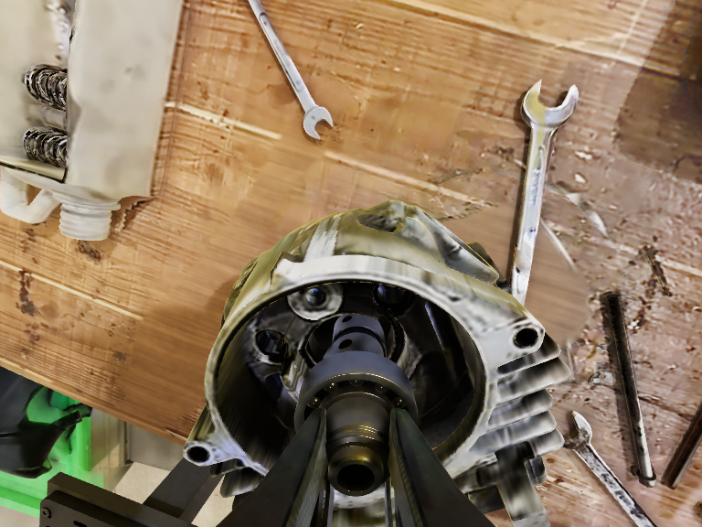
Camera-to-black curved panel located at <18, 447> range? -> Approx. 62 cm
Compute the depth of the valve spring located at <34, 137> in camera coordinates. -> Approx. 24 cm
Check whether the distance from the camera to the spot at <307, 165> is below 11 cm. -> No
